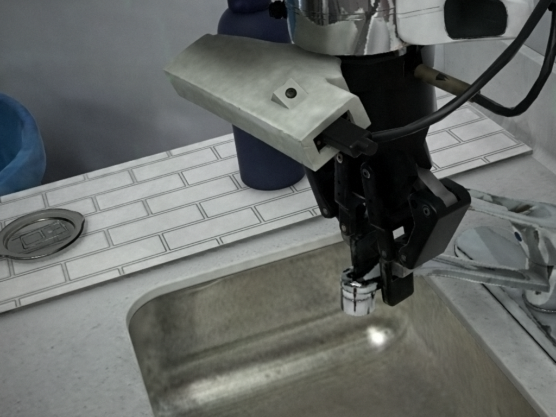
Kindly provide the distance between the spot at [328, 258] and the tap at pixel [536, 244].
26.2 cm
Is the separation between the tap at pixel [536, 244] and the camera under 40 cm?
nope
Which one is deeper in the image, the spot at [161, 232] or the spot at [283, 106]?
the spot at [161, 232]
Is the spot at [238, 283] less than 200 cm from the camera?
yep
